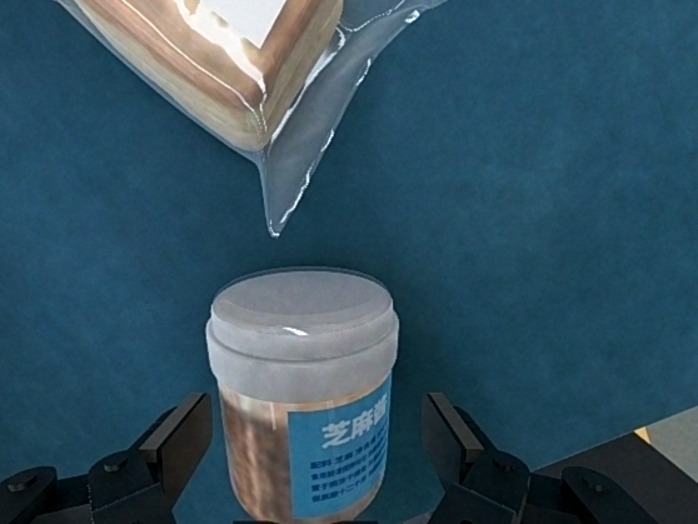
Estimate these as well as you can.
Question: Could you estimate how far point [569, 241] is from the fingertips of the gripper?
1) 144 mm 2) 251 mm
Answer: 1

